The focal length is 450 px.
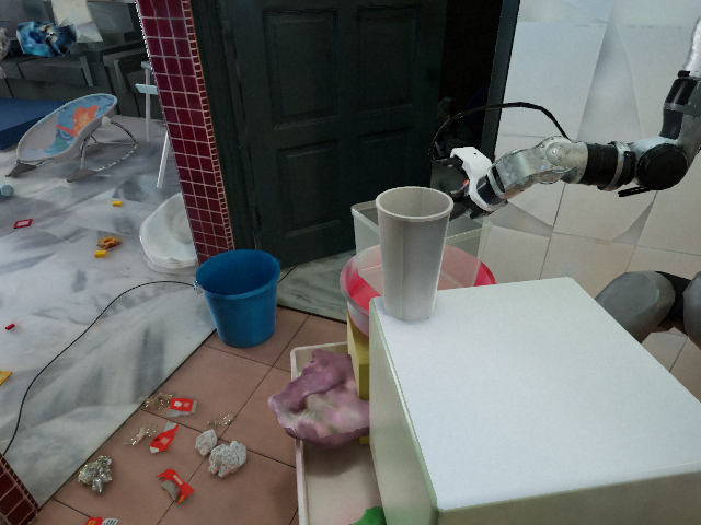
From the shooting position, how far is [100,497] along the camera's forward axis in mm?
1138

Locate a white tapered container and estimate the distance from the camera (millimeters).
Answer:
(403, 264), 511 millimeters

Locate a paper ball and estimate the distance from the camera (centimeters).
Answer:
(202,443), 124.0 centimeters

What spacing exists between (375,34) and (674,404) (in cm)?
153.1

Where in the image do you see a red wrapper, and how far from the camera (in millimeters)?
[173, 481], 1161 millimeters

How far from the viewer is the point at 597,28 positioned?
0.951m

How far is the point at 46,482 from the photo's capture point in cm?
116.1

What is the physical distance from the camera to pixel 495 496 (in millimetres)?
372

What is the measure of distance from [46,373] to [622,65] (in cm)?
185.4

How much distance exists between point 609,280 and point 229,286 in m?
1.249

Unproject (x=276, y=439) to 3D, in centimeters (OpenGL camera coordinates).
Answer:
(-21.1, -50.4, -127.4)

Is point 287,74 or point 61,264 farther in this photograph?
point 61,264

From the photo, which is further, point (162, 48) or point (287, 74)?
point (287, 74)

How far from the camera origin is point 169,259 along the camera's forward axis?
1.878 metres

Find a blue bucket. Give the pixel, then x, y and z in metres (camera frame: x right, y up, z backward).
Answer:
(245, 272), at (-0.393, -0.039, -1.677)

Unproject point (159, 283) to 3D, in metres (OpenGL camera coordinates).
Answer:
(-0.812, -0.091, -1.899)

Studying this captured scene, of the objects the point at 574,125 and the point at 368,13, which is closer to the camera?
the point at 574,125

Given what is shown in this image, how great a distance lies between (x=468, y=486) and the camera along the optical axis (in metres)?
0.378

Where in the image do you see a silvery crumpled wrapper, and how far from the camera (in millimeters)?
(98, 478), 1151 millimeters

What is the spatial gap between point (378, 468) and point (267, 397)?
78.0 cm

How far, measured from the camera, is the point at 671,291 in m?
0.706

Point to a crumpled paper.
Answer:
(231, 462)

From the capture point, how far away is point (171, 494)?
112.3 cm
